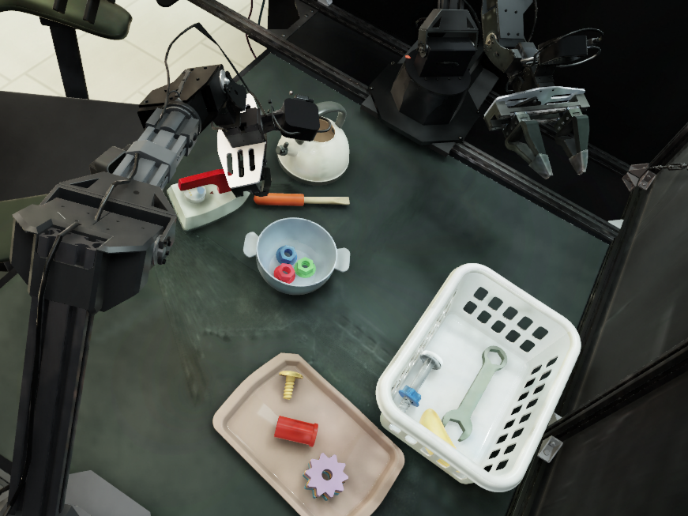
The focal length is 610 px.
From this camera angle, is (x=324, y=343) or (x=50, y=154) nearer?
(x=324, y=343)

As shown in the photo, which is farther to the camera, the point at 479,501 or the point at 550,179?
the point at 550,179

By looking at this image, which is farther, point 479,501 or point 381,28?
point 381,28

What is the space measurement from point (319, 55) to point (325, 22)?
0.11m

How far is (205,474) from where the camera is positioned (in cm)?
74.7

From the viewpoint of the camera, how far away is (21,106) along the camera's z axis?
136.2cm

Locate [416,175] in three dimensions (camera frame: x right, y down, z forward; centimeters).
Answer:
(13.0, -14.7, 108.8)

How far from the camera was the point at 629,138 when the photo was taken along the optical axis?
3.798ft

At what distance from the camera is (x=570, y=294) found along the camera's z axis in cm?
101.6

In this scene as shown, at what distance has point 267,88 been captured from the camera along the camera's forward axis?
112.8 cm

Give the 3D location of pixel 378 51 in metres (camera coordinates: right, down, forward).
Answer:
(0.071, -0.424, 1.254)

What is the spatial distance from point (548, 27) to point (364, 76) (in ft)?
1.15

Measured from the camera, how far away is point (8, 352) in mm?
778

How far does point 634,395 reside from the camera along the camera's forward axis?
68.0cm

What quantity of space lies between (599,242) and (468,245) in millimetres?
257

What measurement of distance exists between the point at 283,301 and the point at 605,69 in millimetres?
706

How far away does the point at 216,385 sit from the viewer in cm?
81.0

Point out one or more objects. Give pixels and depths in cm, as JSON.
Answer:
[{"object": "grey bowl", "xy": [283, 234], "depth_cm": 93.5}, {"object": "purple gear", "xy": [317, 472], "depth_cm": 74.4}, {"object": "grey bolt", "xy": [430, 361], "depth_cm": 86.2}, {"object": "white basket", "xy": [453, 332], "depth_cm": 92.4}, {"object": "red cylinder", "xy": [282, 431], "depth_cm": 76.6}]
